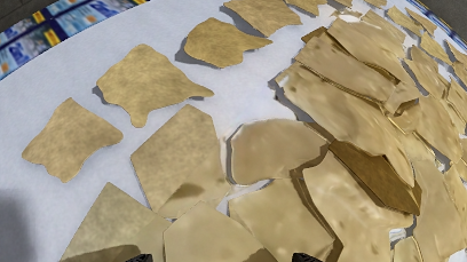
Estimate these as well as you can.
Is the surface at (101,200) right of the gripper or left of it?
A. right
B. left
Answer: B.
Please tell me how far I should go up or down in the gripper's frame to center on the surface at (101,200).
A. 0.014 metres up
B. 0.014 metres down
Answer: A.
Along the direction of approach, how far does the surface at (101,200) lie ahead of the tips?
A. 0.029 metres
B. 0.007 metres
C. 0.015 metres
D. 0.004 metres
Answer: A.
